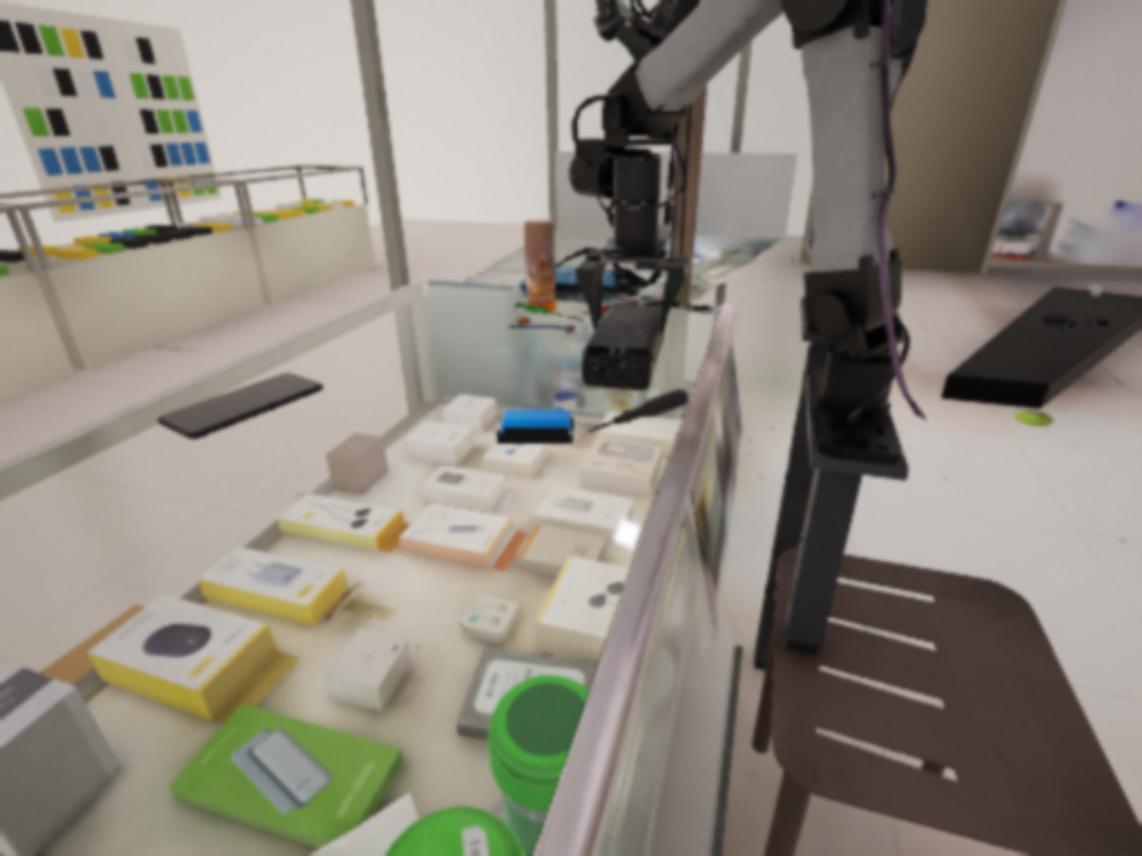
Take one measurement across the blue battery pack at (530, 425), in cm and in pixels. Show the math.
Actual size: about 7.1 cm
Edge pixels: (502, 425), (573, 425)
Size in the image = 573 - 502 = 71 px
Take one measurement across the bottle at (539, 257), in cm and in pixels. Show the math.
Actual size: about 13.5 cm
Edge pixels: (539, 218), (539, 302)
Size in the image = 302 - 218 = 84 px
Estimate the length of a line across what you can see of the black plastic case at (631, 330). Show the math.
Actual size: about 8.2 cm
Edge pixels: (595, 328), (659, 333)
Size in the image = sqrt((659 - 595)^2 + (333 - 328)^2) = 64 px
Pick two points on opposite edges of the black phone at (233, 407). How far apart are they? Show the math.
Actual size: about 15.9 cm
Edge pixels: (171, 430), (311, 380)
Size in the image = sqrt((311 - 171)^2 + (430 - 380)^2) = 149 px
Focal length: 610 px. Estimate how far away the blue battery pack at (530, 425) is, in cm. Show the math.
Distance = focal length * actual size / size in the image = 610 * 7.1 / 71 = 61.0 cm
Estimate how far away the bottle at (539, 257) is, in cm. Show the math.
Distance = focal length * actual size / size in the image = 610 * 13.5 / 84 = 98.0 cm
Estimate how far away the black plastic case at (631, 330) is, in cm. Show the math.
Distance = focal length * actual size / size in the image = 610 * 8.2 / 64 = 78.2 cm
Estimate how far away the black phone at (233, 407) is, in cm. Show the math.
Distance = focal length * actual size / size in the image = 610 * 15.9 / 149 = 65.1 cm
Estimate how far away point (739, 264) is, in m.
1.613
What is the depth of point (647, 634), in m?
0.387
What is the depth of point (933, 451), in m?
2.102
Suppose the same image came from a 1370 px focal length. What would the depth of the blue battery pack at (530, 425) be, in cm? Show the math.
Distance = focal length * actual size / size in the image = 1370 * 7.1 / 71 = 137.0 cm
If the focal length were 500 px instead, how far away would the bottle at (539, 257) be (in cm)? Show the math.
Distance = focal length * actual size / size in the image = 500 * 13.5 / 84 = 80.4 cm
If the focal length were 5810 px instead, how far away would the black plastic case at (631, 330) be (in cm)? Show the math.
Distance = focal length * actual size / size in the image = 5810 * 8.2 / 64 = 744.4 cm
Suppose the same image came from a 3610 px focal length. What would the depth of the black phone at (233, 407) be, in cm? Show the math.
Distance = focal length * actual size / size in the image = 3610 * 15.9 / 149 = 385.2 cm
